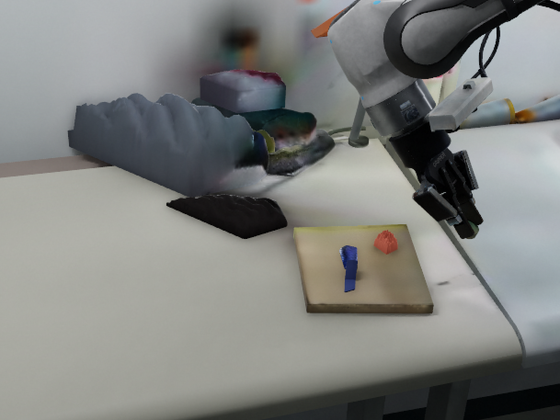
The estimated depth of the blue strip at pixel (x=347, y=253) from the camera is 1.46 meters.
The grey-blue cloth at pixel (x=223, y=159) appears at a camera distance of 1.60 meters.
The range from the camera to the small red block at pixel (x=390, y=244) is 1.47 meters.
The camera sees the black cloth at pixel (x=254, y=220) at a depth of 1.52 meters.
